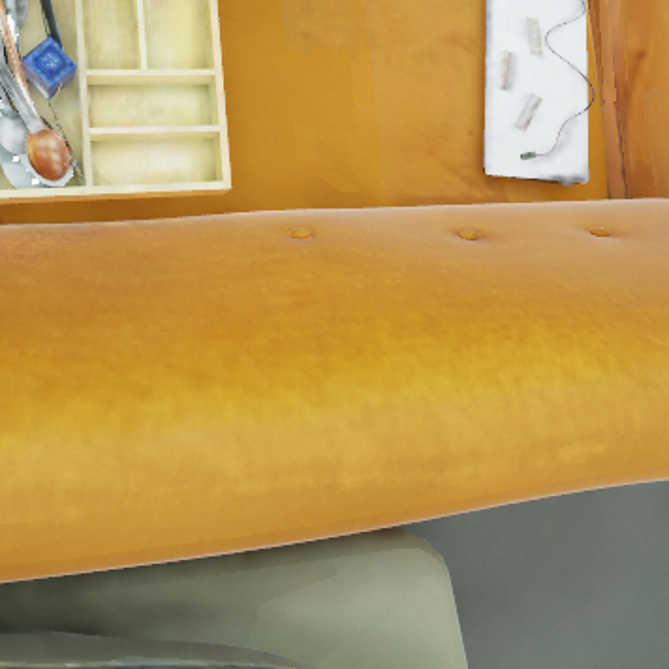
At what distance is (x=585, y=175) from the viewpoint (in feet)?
3.86

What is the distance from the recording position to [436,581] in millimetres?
881

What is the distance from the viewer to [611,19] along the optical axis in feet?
4.04

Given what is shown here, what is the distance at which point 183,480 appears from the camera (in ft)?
1.92

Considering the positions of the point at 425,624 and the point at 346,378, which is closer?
the point at 346,378

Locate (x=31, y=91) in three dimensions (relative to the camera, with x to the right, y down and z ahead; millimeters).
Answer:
(-326, -260, 832)

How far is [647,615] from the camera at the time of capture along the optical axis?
4.216 feet

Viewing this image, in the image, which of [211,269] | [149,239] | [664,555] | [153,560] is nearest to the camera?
[153,560]

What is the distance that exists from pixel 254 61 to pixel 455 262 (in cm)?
42.6

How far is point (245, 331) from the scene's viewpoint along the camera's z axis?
2.211ft

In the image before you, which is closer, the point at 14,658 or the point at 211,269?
the point at 14,658

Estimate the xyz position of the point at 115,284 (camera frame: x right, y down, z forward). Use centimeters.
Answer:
(-19.6, -4.5, 71.7)

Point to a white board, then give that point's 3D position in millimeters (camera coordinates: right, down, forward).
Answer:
[530, 40], at (280, -425, 1168)

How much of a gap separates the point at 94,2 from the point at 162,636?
2.147 ft

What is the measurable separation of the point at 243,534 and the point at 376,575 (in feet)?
0.93

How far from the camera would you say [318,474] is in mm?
621

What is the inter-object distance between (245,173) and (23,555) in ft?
1.99

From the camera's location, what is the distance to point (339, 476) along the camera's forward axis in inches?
24.69
